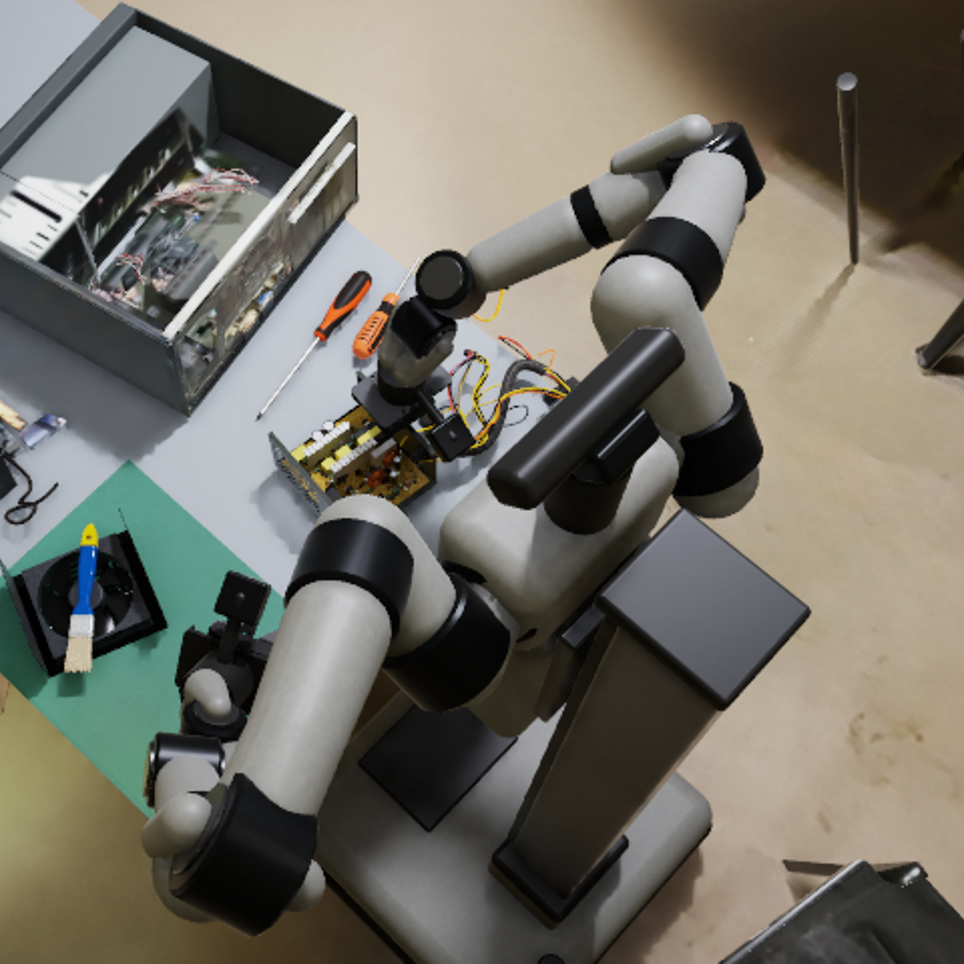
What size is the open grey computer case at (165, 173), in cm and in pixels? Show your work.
Physical span ≈ 44.8 cm
Edge pixels: (42, 333), (251, 64)
Apparent span = sqrt((251 - 42)^2 + (333 - 64)^2) = 341 px
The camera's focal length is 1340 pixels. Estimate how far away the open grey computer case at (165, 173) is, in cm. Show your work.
Depth = focal length * physical span / apparent span = 1340 * 44.8 / 341 = 176.0 cm
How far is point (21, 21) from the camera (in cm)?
202.9
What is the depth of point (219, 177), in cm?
179.3
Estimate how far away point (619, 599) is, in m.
1.032
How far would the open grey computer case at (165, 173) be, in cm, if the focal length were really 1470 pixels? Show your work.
Depth = focal length * physical span / apparent span = 1470 * 44.8 / 341 = 193.1 cm
